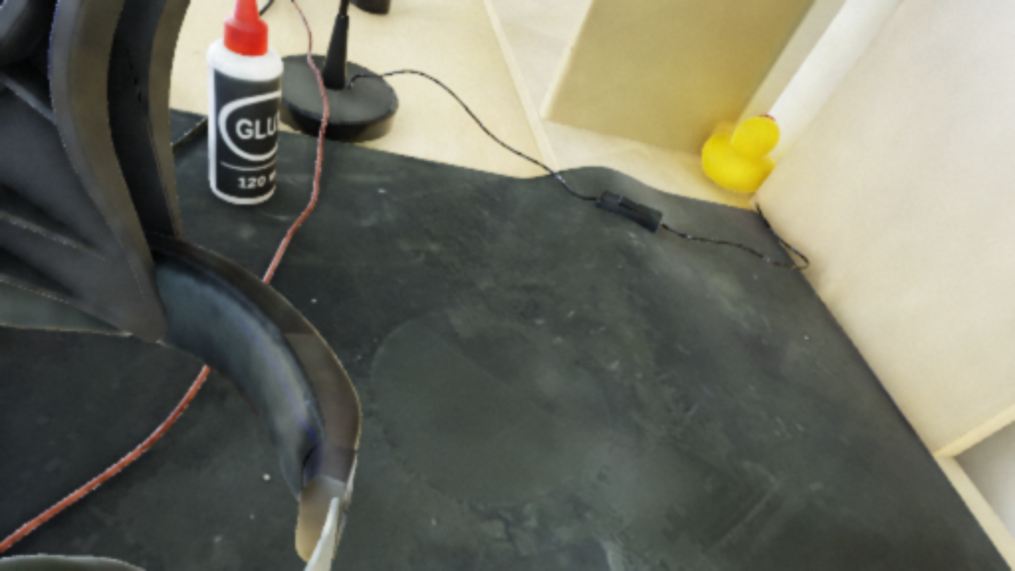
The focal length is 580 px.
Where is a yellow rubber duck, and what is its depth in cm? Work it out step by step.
Pixel: (748, 161)
Endpoints: (733, 132), (759, 186)
Size in the image = √((759 - 733)² + (186 - 132)²) = 60 px
Real size ≈ 6.4 cm
Depth = focal length · real size / size in the image = 580 · 6.4 / 60 = 61.9 cm
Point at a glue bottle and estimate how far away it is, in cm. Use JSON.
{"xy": [248, 167], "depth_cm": 38.2}
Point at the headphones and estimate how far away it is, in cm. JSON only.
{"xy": [310, 391], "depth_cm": 16.0}
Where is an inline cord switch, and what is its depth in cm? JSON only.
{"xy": [609, 201], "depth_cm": 50.2}
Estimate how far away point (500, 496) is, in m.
0.312
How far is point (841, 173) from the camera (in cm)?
52.7
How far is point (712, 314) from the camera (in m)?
0.457
